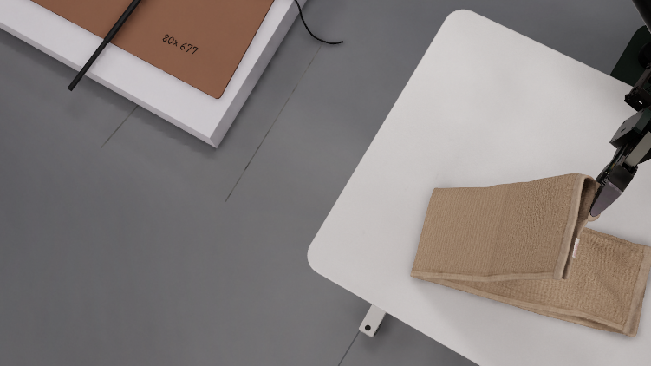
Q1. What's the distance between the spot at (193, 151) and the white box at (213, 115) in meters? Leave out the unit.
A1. 0.14

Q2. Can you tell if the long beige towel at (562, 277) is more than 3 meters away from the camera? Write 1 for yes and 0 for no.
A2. 0

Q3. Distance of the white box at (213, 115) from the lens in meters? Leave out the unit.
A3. 2.45

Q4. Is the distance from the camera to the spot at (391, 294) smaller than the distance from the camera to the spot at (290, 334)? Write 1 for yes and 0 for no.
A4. 1

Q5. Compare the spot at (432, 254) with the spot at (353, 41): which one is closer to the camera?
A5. spot at (432, 254)

